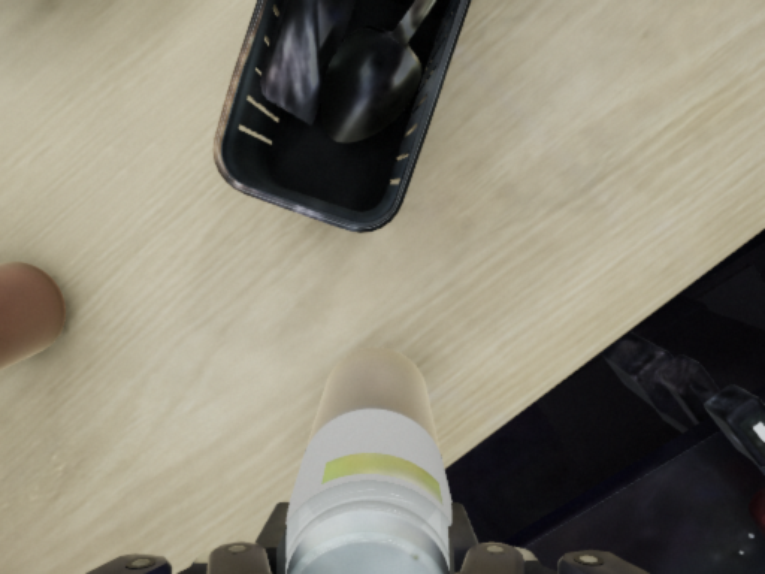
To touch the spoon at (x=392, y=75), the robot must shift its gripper 0.7 cm to the right, 16.1 cm up and 6.3 cm forward.
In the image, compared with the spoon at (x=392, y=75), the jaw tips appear lower.
